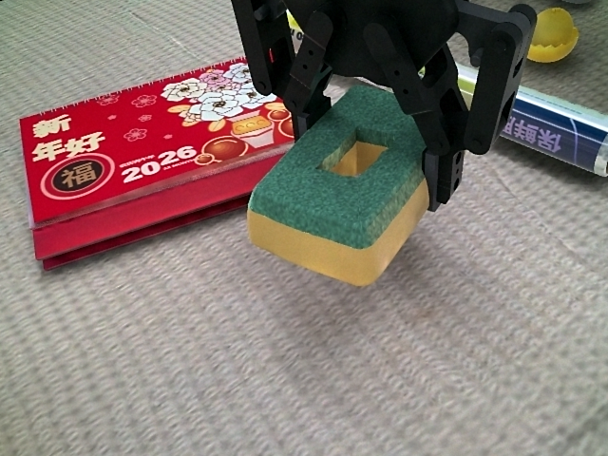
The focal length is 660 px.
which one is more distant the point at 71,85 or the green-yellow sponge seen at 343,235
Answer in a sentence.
The point at 71,85, it's more distant.

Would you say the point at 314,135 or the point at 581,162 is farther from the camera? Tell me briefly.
The point at 581,162, I'd say.

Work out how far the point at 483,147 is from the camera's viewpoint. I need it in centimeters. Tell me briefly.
Estimated at 28.5 centimeters.

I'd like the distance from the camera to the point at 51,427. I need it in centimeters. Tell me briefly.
Somewhere near 32.5 centimeters.

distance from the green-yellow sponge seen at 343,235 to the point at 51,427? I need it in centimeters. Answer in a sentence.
My estimate is 17.3 centimeters.

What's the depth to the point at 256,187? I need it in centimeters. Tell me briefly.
Somewhere near 30.9 centimeters.

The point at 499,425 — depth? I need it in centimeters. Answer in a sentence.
I'd estimate 30.2 centimeters.

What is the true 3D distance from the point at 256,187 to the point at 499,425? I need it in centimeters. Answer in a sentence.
I'd say 15.5 centimeters.

